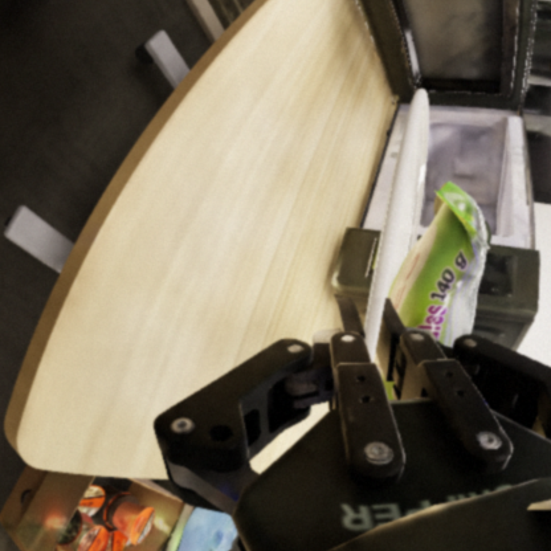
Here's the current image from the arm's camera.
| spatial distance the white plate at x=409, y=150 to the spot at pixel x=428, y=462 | 118 millimeters |
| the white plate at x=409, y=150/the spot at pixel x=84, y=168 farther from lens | the spot at pixel x=84, y=168 |
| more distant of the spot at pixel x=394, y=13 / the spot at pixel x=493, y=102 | the spot at pixel x=493, y=102 |
